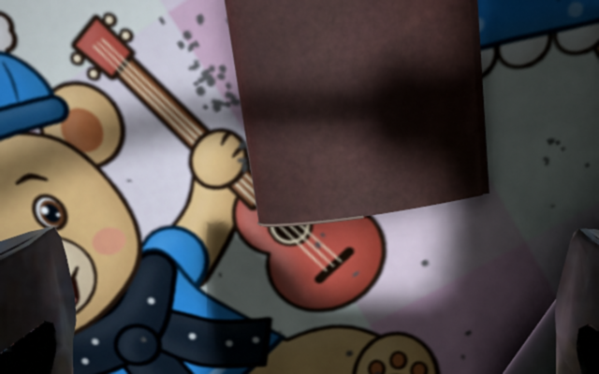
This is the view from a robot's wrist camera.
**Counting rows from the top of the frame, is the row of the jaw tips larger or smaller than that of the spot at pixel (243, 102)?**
larger

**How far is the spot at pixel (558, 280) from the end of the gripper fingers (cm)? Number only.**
7.1

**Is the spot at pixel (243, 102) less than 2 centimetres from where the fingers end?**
no

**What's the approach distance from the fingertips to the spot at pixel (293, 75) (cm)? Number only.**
4.4

